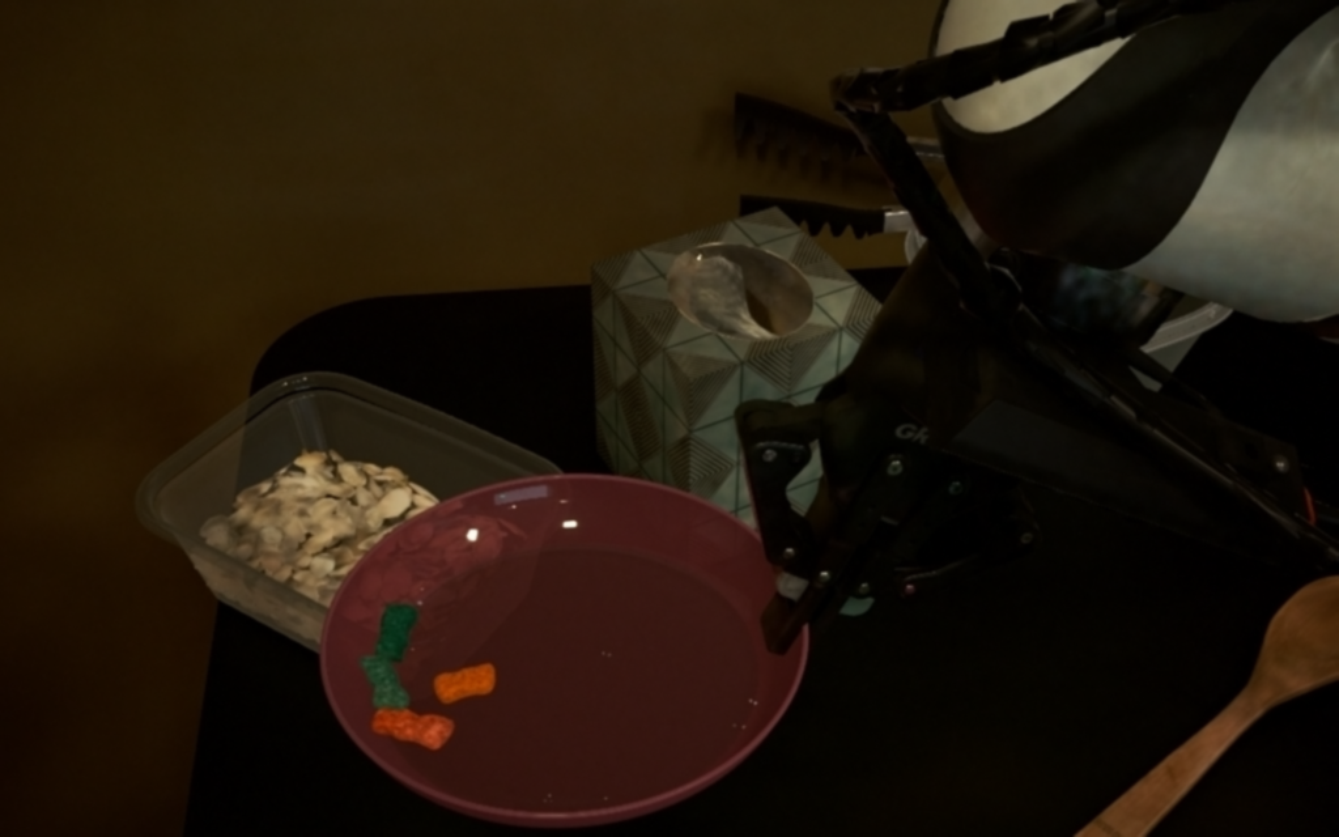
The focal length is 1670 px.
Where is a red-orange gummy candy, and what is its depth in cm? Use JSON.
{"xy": [436, 736], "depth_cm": 61.6}
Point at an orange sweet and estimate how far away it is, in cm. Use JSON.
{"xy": [466, 679], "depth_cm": 63.9}
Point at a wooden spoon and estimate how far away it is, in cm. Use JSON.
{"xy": [1310, 631], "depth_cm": 82.5}
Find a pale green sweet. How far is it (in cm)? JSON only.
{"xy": [386, 689], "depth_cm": 63.6}
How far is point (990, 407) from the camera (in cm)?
47.8
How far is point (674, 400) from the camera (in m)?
0.807
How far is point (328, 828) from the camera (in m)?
0.746
